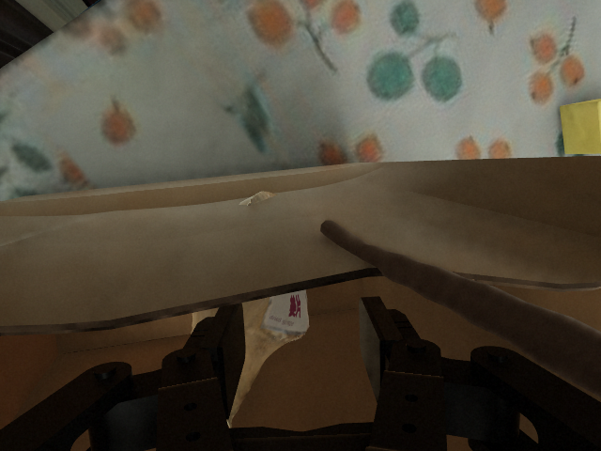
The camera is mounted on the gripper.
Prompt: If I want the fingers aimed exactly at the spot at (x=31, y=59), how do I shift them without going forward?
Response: 16.2 centimeters left and 11.2 centimeters up.

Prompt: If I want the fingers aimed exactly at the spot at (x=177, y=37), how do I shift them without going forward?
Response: 7.7 centimeters left and 12.8 centimeters up.

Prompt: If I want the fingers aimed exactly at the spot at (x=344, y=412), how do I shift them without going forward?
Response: 2.0 centimeters right and 5.8 centimeters down.

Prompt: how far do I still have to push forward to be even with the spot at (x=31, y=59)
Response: 13.7 centimeters.

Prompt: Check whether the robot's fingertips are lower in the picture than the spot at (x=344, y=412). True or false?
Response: False.

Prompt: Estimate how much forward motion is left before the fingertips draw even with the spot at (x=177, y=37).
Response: 15.2 centimeters.

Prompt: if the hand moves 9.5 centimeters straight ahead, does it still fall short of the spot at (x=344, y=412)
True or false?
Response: False.

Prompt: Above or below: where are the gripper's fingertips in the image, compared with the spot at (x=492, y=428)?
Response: Above.

